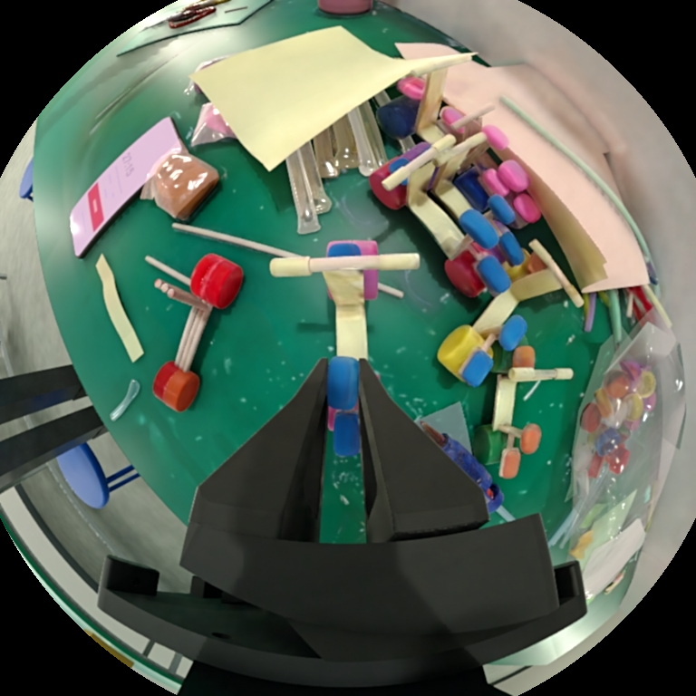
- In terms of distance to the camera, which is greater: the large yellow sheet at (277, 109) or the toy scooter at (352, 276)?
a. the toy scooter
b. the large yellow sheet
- b.
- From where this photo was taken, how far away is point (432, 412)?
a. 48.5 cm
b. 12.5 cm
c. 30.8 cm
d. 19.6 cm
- d.
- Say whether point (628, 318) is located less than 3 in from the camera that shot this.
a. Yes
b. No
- b.
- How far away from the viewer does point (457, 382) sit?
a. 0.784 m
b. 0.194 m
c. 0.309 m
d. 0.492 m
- b.
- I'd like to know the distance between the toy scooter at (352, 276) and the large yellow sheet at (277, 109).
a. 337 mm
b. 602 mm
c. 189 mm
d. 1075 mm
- c.
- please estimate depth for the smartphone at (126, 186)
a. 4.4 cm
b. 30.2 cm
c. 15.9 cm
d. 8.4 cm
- c.
